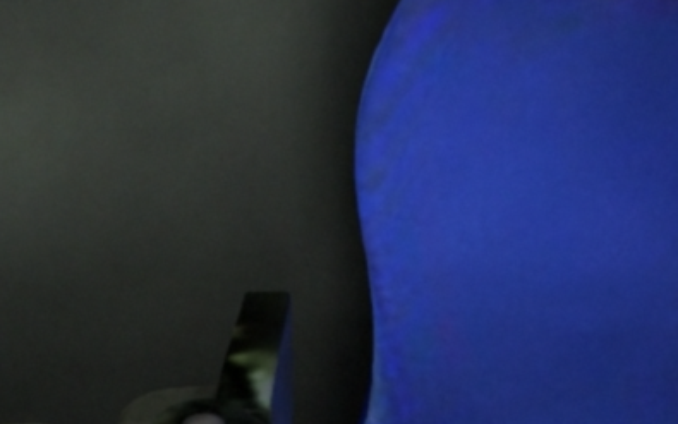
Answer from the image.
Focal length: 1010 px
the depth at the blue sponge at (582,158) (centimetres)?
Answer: I'd say 16.7 centimetres.
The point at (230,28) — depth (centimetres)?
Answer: Roughly 17.9 centimetres from the viewpoint.
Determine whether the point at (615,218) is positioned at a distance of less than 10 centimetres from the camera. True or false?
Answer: False.
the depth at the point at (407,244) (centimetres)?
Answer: Roughly 17.1 centimetres.
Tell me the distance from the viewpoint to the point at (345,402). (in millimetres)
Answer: About 208 millimetres.
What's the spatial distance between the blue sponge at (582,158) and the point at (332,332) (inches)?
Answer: They're about 2.5 inches apart.
